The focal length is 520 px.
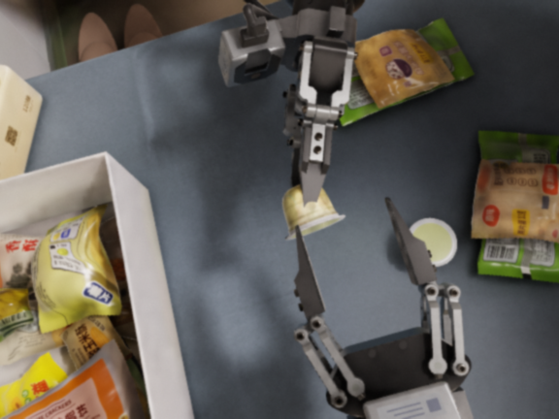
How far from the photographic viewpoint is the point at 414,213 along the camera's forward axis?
1.814ft

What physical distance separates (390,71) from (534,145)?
0.164 m

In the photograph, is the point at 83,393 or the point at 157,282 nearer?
the point at 83,393

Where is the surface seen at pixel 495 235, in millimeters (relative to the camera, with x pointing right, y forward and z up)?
(208, 515, -25)

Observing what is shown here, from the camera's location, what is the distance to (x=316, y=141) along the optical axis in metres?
0.372

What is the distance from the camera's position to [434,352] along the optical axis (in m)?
0.326

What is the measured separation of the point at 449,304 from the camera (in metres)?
0.333

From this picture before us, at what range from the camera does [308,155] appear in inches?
14.52

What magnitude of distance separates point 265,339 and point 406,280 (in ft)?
0.509

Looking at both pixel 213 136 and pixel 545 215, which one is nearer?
pixel 545 215

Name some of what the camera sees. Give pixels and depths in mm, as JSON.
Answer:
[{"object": "beige cracker pack", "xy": [512, 208], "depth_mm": 512}, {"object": "jelly cup", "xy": [303, 215], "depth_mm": 370}, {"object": "golden brown cracker pack", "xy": [412, 70], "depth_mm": 562}, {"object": "pale yellow chips bag", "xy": [61, 294], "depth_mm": 477}]

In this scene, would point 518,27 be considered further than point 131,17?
No

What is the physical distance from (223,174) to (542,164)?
0.324 metres

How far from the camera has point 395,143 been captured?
57.4cm

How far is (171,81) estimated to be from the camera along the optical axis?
2.007ft

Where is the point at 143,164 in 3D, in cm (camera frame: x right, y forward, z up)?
(-15.6, 58.8, 5.2)

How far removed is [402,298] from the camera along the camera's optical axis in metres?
0.532

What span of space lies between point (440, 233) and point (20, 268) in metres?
0.426
